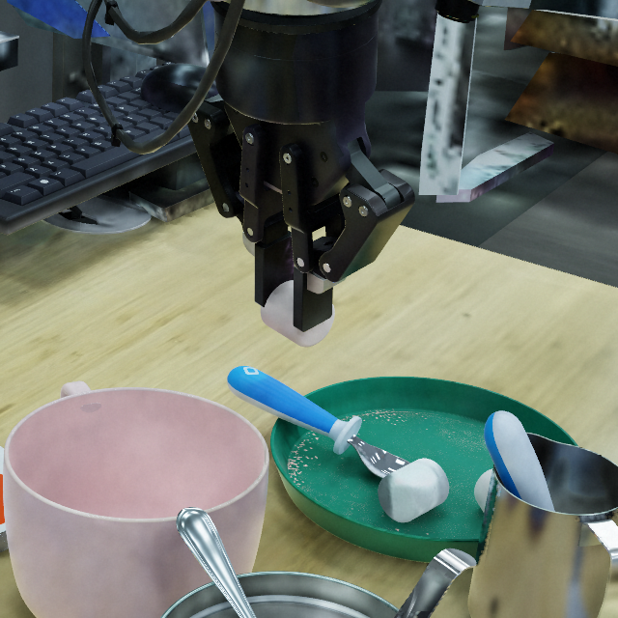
So how far away from us is the utensil near (499, 444) in this picture? (Unit: millimetres) Roughly 746 mm.
What's the z-distance of the white marshmallow near (400, 503) from the camera? (Unit: millimetres) About 850 mm.
quick check: the spot at pixel (300, 300) or the spot at pixel (415, 255) closer to cam? Looks like the spot at pixel (300, 300).
Am I right that the spot at pixel (597, 563) is closer to the camera than the spot at pixel (69, 114), or not? Yes
Estimate the distance from the camera to the spot at pixel (189, 374). (Unit: millimetres) Maybe 1004 mm.
Say the depth of the spot at pixel (289, 143). (Unit: millimetres) That's 716 mm.
At what distance from the camera does the spot at pixel (160, 206) appear? (Unit: millimetres) Close to 1223 mm.
The white marshmallow near (400, 503) is how far from the utensil near (499, 444)? (Unit: millimetres) roughly 119 mm
